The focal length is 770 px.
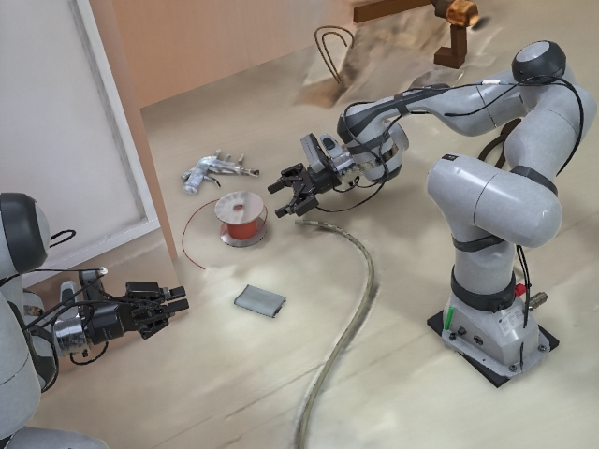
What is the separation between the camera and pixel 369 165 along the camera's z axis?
66.64 inches

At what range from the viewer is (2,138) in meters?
1.337

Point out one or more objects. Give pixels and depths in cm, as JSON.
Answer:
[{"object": "olive-beige hose", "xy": [328, 225], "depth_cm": 183.7}, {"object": "metal air gun", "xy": [228, 166], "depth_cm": 201.6}]

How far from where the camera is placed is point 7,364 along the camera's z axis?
2.970ft

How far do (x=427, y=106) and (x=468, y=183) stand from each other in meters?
0.346

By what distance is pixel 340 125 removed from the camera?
5.525 feet

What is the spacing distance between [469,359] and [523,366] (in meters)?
0.104

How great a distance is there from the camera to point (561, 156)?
1.378 metres

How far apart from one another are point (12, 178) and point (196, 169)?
0.679 meters

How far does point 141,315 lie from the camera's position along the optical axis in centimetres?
141.1

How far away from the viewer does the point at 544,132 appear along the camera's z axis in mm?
1374

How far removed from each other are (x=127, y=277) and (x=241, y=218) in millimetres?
327

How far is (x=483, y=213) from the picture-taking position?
4.362ft

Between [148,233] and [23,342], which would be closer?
[23,342]

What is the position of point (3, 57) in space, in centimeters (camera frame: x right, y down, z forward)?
(-49.6, -28.0, 128.3)

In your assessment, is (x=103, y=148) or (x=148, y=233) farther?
(x=148, y=233)

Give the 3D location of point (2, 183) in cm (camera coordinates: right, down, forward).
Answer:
(-53.1, -7.3, 136.8)
